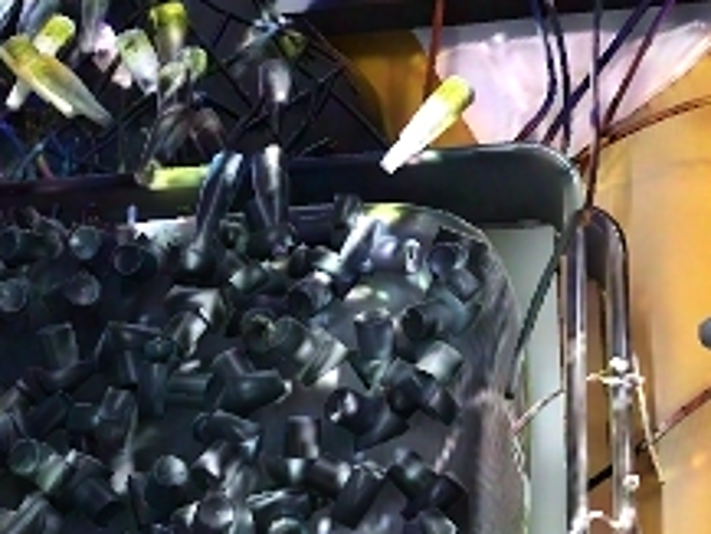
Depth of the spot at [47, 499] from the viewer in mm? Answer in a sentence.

That's 714 millimetres.

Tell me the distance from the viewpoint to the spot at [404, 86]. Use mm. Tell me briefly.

About 904 millimetres.

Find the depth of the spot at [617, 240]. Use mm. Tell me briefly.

Maybe 783 millimetres.

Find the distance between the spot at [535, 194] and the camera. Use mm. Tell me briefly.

Roughly 782 millimetres.

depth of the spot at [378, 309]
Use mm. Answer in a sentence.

It's about 724 millimetres away.

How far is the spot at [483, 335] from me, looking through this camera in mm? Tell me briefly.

725 millimetres or so.

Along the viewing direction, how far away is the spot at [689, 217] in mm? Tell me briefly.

Roughly 831 millimetres.

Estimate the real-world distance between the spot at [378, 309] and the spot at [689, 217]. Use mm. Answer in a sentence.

It comes to 175 millimetres.

